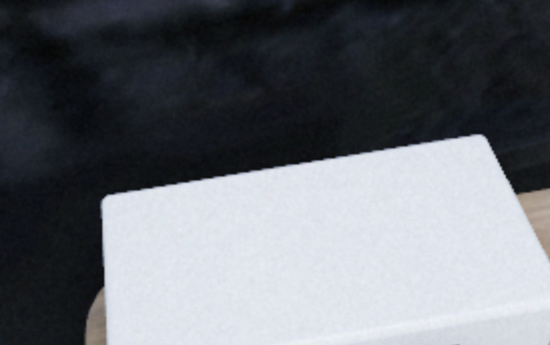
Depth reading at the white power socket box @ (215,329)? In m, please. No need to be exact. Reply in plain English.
From where the picture was taken, the white power socket box @ (215,329) is about 0.23m away.

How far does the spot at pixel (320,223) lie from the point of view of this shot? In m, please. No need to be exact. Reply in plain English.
In this image, the depth of the spot at pixel (320,223) is roughly 0.26m.

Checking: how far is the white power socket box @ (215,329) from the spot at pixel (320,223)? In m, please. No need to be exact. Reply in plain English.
The distance of the white power socket box @ (215,329) from the spot at pixel (320,223) is about 0.05m.

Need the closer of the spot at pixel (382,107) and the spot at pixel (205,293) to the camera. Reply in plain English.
From the camera's viewpoint, the closer of the spot at pixel (382,107) and the spot at pixel (205,293) is the spot at pixel (205,293).

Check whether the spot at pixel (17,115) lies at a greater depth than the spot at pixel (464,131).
No

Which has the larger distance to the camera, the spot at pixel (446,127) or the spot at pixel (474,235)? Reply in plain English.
Of the spot at pixel (446,127) and the spot at pixel (474,235), the more remote from the camera is the spot at pixel (446,127).

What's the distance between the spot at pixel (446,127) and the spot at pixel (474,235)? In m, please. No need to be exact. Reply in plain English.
The direct distance between the spot at pixel (446,127) and the spot at pixel (474,235) works out to 0.13m.

